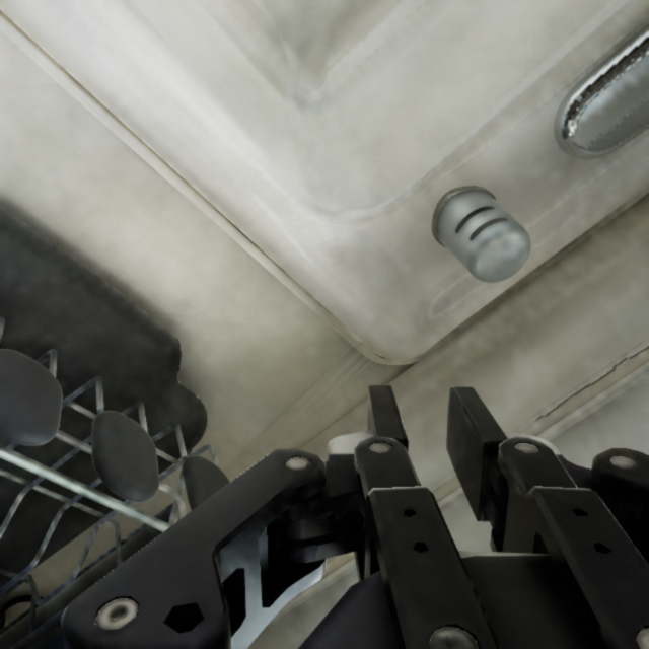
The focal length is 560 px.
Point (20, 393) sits 24.9 cm from the camera.
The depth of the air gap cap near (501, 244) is 32.6 cm.
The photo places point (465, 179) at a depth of 36.0 cm.
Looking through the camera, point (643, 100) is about 34.1 cm away.
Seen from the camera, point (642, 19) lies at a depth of 32.5 cm.
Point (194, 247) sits 35.3 cm from the camera.
